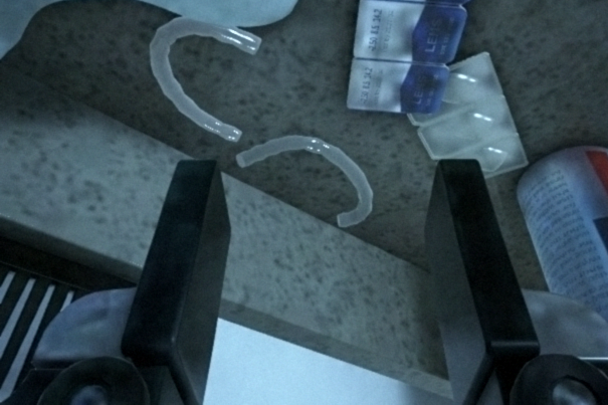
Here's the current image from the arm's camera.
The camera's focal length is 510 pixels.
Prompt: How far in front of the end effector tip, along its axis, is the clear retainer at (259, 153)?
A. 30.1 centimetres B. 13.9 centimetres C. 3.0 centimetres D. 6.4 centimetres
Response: B

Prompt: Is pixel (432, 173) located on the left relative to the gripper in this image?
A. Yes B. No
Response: B

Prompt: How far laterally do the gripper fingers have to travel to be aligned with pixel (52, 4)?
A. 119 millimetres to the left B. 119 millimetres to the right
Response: A

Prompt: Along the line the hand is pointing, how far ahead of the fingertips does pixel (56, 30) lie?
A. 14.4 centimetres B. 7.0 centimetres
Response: A

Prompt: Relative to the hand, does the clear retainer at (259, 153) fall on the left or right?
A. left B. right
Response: A

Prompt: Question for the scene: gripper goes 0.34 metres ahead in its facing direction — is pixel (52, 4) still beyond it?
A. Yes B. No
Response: B

